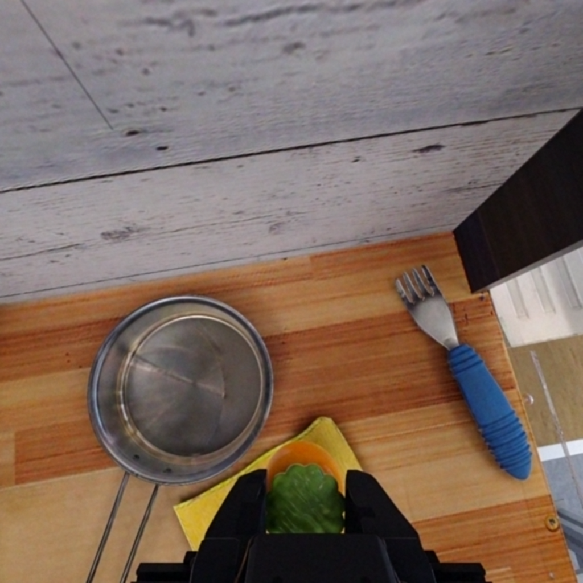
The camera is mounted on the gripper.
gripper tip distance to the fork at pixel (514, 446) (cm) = 13.7
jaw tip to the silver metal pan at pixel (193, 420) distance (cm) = 10.2
